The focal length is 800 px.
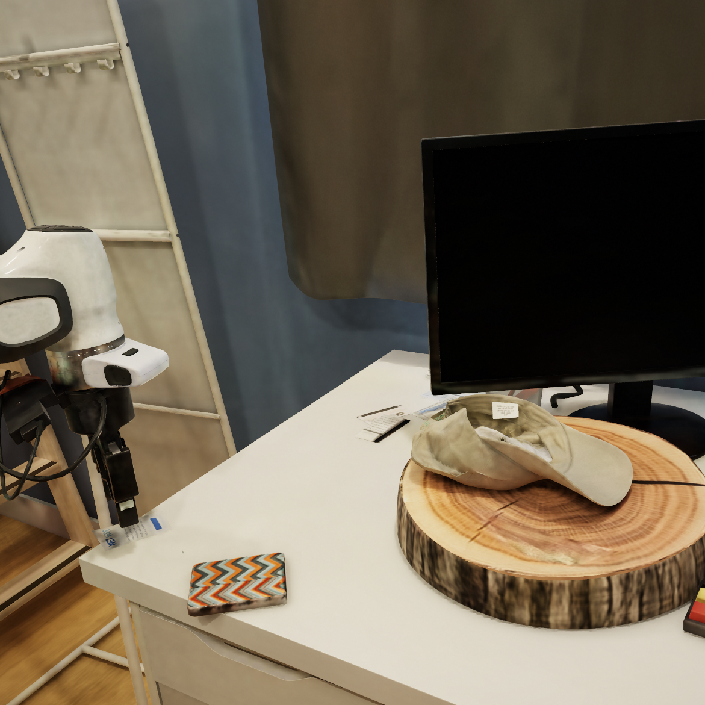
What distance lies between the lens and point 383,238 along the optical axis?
52.55 inches

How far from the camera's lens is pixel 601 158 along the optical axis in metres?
0.954

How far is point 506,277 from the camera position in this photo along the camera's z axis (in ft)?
3.283

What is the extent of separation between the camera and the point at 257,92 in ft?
4.958

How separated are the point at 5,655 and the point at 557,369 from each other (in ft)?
5.198

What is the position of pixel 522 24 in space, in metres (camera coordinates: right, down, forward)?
(0.243, -0.469, 1.130)

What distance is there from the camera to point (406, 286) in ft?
4.383

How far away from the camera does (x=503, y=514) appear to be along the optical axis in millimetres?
831

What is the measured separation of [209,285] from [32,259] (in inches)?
36.62

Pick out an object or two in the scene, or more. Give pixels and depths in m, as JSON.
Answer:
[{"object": "patterned small case", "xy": [268, 587], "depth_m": 0.839}, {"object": "white card", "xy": [388, 423], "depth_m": 1.215}, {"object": "beige cap", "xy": [474, 447], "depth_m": 0.851}, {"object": "flat sachet", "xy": [105, 539], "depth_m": 0.976}]

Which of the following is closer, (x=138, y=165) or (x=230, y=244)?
(x=138, y=165)

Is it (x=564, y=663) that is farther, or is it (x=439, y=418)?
(x=439, y=418)

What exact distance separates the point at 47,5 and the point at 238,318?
27.49 inches

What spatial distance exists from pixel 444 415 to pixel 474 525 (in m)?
0.205

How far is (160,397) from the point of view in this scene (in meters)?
1.727

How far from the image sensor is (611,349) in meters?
1.034

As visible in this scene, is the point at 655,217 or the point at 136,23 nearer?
the point at 655,217

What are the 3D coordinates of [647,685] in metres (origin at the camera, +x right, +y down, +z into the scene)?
(0.254, 0.287, 0.687)
